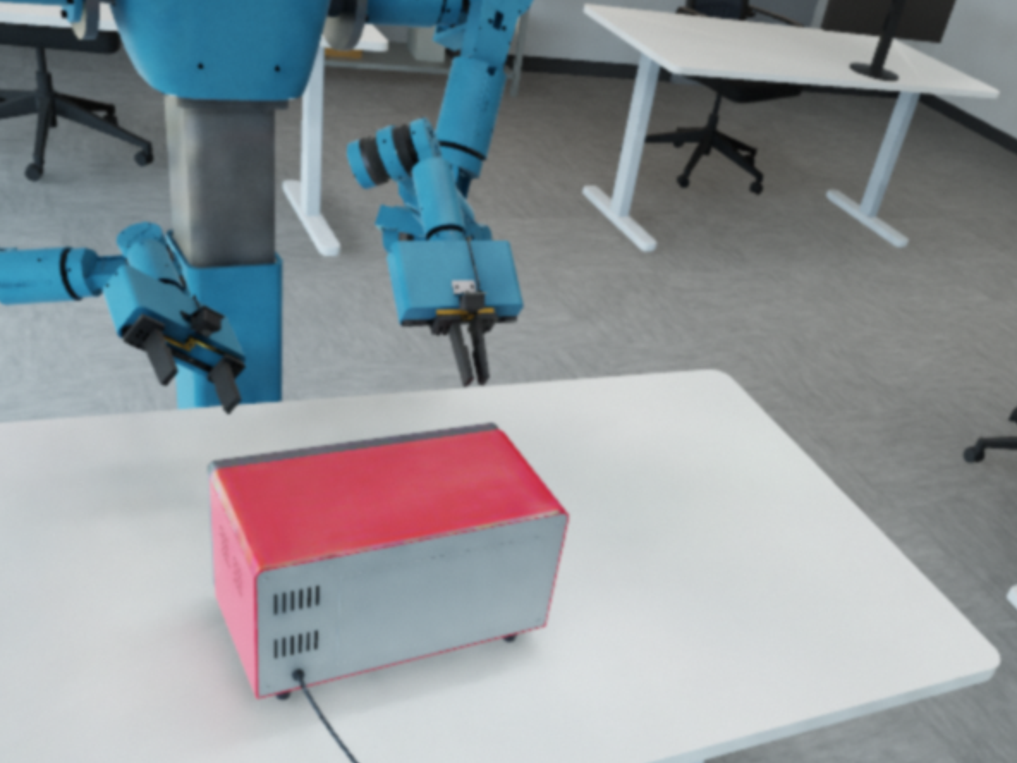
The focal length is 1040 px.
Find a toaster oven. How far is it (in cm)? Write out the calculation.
Pixel: (447, 530)
Edges: (213, 584), (564, 536)
Span in the image = sqrt((564 - 213)^2 + (584 - 536)^2) = 354 px
Real span: about 37.2 cm
Depth = focal length * real span / span in the image = 1040 * 37.2 / 354 = 109.3 cm
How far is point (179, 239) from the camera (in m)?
1.571
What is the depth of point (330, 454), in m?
1.105
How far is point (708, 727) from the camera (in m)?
1.180
